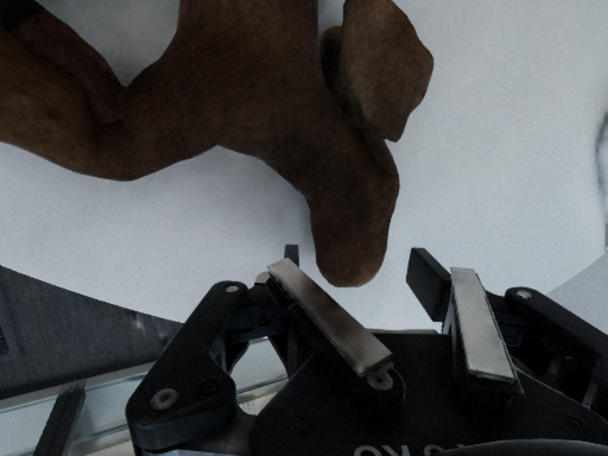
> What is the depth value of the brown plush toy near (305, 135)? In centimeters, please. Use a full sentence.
Looking through the camera, the brown plush toy near (305, 135) is about 11.0 cm away.
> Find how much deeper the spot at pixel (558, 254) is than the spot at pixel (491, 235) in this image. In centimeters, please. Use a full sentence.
Relative to the spot at pixel (491, 235), the spot at pixel (558, 254) is further back by 5.2 cm.
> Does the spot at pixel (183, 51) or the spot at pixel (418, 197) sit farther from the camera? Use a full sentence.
Ranking the spot at pixel (183, 51) and the spot at pixel (418, 197) by depth, the farther comes out as the spot at pixel (418, 197).
